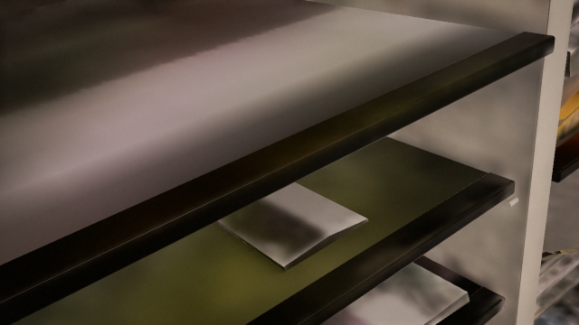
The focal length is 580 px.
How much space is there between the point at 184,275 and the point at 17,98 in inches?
3.58

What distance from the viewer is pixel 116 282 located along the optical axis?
215mm

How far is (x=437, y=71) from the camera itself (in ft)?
0.617

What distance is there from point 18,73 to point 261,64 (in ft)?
0.354

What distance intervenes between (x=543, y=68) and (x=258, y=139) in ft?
0.395

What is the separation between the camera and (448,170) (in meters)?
0.261

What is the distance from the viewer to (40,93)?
0.219 meters

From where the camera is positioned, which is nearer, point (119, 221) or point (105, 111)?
point (119, 221)

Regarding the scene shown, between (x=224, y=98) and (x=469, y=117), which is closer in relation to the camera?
(x=224, y=98)

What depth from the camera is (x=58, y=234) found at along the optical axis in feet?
0.424

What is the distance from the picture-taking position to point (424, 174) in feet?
0.851

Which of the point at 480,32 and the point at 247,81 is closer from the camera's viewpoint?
the point at 247,81

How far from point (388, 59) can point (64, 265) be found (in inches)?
5.34

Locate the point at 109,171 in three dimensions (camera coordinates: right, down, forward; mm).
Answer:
(-48, 2, 154)

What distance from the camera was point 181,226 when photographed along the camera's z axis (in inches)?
5.09

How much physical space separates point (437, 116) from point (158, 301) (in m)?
0.148

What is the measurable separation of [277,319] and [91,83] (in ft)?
0.375

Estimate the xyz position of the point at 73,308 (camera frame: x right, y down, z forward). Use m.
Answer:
(-0.076, 0.051, 0.204)

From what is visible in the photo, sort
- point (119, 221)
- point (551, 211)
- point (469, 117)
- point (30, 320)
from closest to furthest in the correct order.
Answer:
point (119, 221)
point (30, 320)
point (469, 117)
point (551, 211)

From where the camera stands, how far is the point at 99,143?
171 millimetres

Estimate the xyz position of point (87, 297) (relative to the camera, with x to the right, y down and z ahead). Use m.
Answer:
(-0.073, 0.049, 0.209)

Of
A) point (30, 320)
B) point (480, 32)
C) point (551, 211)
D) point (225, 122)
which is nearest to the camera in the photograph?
point (225, 122)

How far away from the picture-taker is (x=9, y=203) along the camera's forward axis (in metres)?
0.145
